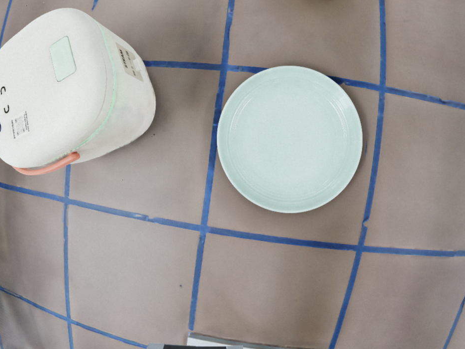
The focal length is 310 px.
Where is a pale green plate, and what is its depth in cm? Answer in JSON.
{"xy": [292, 140], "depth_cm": 41.8}
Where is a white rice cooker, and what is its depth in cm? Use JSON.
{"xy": [63, 111], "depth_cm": 27.5}
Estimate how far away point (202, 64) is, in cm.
44.3
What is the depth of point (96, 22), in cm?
30.2
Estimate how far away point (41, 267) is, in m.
0.502
